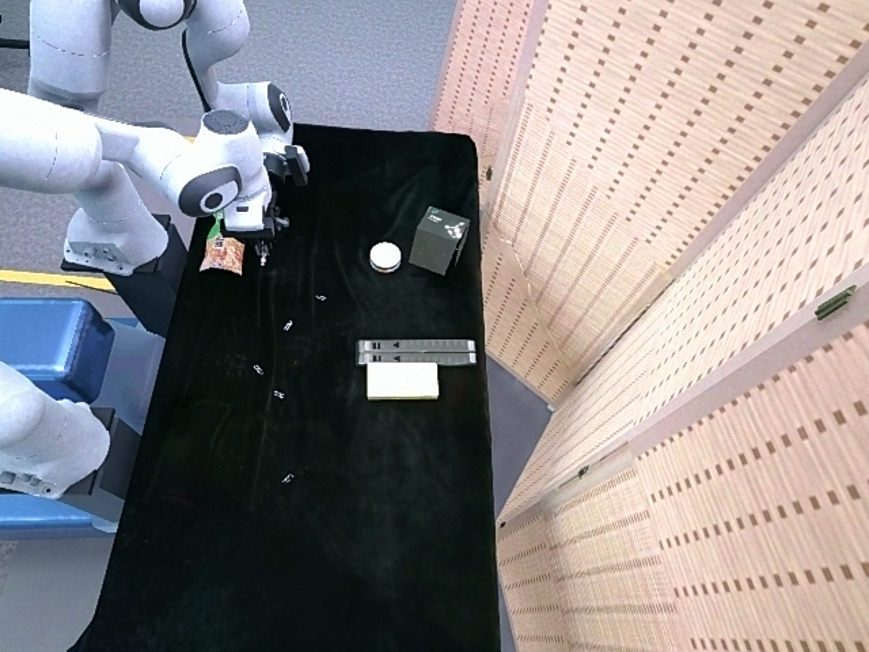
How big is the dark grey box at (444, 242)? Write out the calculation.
True size ≈ 11.7 cm
Endpoints: (415, 232), (461, 249)
Size in pixels = √((461 − 415)² + (249 − 232)²) = 49 px
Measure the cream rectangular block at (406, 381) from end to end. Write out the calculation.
True size ≈ 14.9 cm
Endpoints: (368, 381), (436, 381)
Size in pixels = 436 − 368 = 68 px
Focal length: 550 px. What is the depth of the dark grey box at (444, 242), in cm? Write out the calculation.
Distance = focal length × true size / size in pixels = 550 × 11.7 / 49 = 131.3 cm
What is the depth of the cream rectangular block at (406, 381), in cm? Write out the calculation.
Distance = focal length × true size / size in pixels = 550 × 14.9 / 68 = 120.5 cm
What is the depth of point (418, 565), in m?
1.033
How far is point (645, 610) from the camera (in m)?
0.875
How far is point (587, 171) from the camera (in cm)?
120.0
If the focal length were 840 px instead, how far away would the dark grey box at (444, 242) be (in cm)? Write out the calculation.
Distance = focal length × true size / size in pixels = 840 × 11.7 / 49 = 200.6 cm
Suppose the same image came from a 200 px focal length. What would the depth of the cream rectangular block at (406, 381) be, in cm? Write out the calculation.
Distance = focal length × true size / size in pixels = 200 × 14.9 / 68 = 43.8 cm
